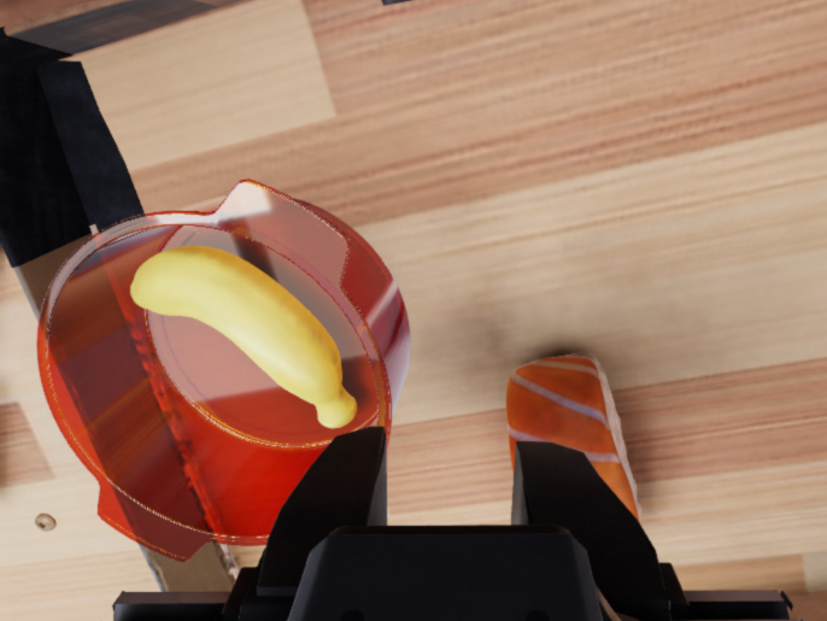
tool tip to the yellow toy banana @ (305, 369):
5.5 cm
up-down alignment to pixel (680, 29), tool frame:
Up by 8.8 cm
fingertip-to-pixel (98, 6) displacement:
Left by 7.7 cm, up by 9.3 cm, forward by 4.0 cm
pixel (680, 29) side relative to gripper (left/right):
Right
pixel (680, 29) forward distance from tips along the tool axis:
4.5 cm
